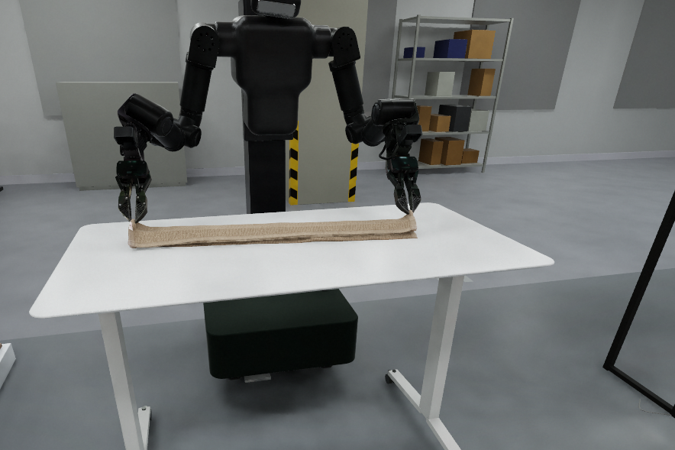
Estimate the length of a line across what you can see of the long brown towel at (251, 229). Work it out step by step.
Actual size ≈ 78.8 cm
Endpoints: (128, 233), (416, 224)
Size in pixels = √((416 - 128)² + (233 - 224)²) = 288 px
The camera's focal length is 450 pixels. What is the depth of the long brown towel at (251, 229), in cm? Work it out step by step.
Depth = focal length · actual size / size in pixels = 450 · 78.8 / 288 = 123.1 cm
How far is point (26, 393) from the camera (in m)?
1.847
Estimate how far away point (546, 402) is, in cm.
181.6
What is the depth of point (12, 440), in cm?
161.0
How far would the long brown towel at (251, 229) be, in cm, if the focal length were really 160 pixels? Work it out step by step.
Depth = focal length · actual size / size in pixels = 160 · 78.8 / 288 = 43.8 cm
